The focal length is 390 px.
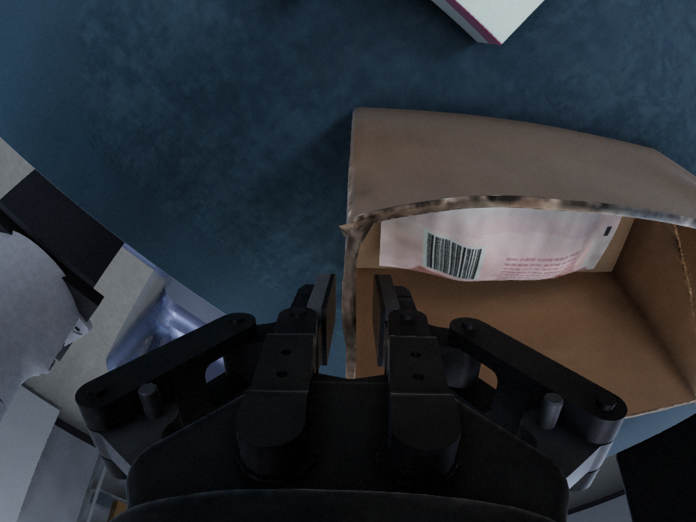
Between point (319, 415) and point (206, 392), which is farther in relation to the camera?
point (206, 392)

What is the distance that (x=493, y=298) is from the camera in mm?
261

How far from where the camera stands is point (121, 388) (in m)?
0.076

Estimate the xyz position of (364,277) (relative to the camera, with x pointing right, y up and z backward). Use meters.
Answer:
(0.012, -0.012, -0.284)

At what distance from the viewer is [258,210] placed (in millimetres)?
270

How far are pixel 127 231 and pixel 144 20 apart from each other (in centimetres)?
17.3

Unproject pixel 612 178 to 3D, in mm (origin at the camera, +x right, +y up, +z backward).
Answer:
(108, 34, -129)

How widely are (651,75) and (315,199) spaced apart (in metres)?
0.251

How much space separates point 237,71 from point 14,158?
148.0 centimetres

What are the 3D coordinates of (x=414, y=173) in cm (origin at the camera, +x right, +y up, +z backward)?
(2.1, 2.7, -11.6)

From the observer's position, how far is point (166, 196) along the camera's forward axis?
0.264 metres

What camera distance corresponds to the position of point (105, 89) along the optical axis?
0.684 feet

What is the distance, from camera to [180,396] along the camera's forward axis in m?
0.089

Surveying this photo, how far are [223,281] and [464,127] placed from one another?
9.05 inches

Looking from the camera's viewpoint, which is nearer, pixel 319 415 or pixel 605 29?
pixel 319 415

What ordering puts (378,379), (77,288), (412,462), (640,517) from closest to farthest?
(412,462), (378,379), (77,288), (640,517)

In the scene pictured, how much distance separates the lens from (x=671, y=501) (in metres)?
0.792

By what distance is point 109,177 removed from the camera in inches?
9.99

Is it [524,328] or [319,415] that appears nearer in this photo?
[319,415]

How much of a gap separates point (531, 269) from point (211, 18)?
25.4 centimetres

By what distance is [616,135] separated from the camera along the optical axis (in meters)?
0.211

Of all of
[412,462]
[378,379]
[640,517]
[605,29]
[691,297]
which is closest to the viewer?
[412,462]

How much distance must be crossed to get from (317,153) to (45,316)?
1.012 feet
